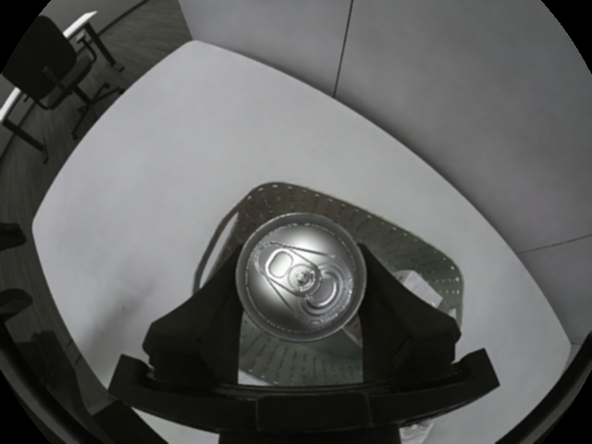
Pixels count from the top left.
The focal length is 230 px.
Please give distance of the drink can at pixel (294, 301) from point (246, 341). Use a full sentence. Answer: Taking depth into account, the drink can at pixel (294, 301) and point (246, 341) are 13.7 cm apart.
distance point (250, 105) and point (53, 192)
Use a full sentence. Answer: The actual distance between point (250, 105) and point (53, 192) is close to 47.1 cm.
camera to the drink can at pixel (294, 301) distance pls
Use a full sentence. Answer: The distance from the camera to the drink can at pixel (294, 301) comes out to 8.9 cm.
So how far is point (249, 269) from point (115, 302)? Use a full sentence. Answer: The estimated distance from point (115, 302) to point (249, 269) is 29.5 cm.
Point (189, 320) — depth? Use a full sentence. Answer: The range from the camera to point (189, 320) is 6.4 cm.
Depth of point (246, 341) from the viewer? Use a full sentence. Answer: The depth at point (246, 341) is 19.1 cm.
